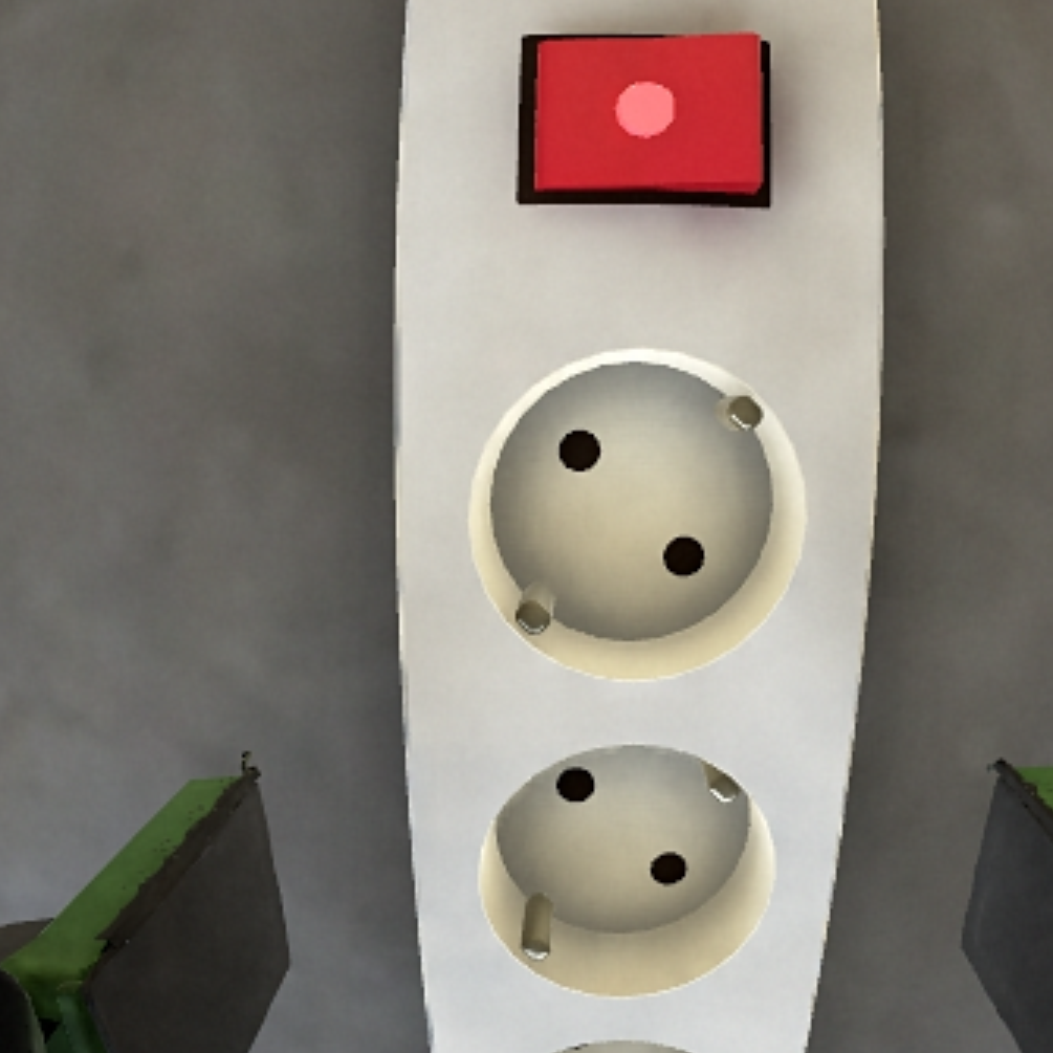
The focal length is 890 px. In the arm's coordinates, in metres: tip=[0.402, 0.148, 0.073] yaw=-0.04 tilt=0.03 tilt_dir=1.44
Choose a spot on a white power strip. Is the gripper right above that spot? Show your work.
White power strip: at (730, 451)
Spot straight below the gripper: (624, 754)
Gap right in the image ≈ 0.012 m
Gap up in the image ≈ 0.040 m
Image right, in the arm's axes = (cos(yaw), sin(yaw)) = (cos(-0.04), sin(-0.04)) = (0.999, -0.040)
Image up, in the arm's axes = (-sin(yaw), cos(yaw)) = (0.040, 0.999)
Move = gap right × image right + gap up × image up = 0.012 × (0.999, -0.040) + 0.040 × (0.040, 0.999) = (0.014, 0.039) m
Target = tip + move = (0.402, 0.148) + (0.014, 0.039) = (0.416, 0.187) m
Distance to move = √(0.014² + 0.039²) = 0.041 m
Lined up (within 0.02 m)? 0.041 ≥ 0.02, so no
